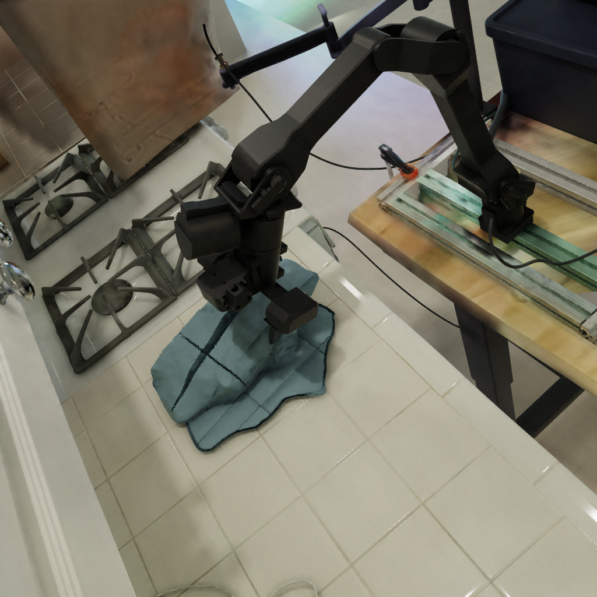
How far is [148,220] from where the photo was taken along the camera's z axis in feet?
4.02

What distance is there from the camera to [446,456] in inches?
29.72

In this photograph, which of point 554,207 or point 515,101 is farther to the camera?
point 515,101

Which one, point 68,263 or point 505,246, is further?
point 68,263

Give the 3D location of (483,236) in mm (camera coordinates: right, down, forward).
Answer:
(328, -110, 1073)

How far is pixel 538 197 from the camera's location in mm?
1081

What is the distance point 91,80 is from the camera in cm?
119.8

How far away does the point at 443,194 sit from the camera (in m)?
1.11

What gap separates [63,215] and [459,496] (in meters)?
1.11

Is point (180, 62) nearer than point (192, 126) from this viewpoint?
Yes

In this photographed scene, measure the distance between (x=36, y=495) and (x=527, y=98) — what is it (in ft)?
3.79

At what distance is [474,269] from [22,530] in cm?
91.2

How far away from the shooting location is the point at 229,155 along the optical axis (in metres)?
1.30

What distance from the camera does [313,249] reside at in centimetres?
104.7

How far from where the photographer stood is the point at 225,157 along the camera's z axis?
1.30 m

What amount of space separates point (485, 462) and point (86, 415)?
635mm

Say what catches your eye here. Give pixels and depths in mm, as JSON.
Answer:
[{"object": "stove burner grate", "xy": [139, 228], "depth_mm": 1257}]

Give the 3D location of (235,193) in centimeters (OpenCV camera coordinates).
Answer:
(-7.3, -12.1, 70.1)
